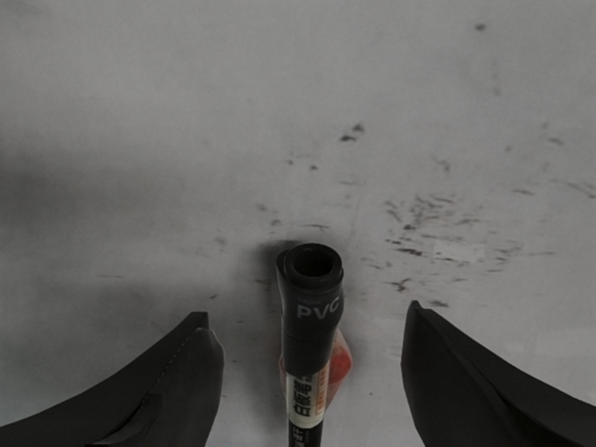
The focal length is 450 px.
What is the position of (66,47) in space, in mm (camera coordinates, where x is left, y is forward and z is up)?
(59, 114, 45)

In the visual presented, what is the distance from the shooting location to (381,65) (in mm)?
116

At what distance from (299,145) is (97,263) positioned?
8.6 cm

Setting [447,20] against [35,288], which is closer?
[447,20]

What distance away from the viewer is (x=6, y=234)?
15.2 centimetres

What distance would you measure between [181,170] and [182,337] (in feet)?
0.180

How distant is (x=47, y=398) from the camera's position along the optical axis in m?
0.213

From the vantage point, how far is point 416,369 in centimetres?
10.6

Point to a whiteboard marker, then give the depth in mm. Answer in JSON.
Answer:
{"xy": [303, 328], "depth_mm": 135}

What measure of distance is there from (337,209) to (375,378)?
9.6 cm

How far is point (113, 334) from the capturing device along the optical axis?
184 millimetres

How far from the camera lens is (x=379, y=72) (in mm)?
118

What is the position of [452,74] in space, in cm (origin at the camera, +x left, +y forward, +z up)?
(-4.1, 11.8, 3.9)

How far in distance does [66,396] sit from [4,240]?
0.314 feet

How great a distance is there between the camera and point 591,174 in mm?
136

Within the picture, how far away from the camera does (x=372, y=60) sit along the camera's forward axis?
0.379 feet

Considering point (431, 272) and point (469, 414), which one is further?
point (431, 272)

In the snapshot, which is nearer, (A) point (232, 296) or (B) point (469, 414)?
(B) point (469, 414)
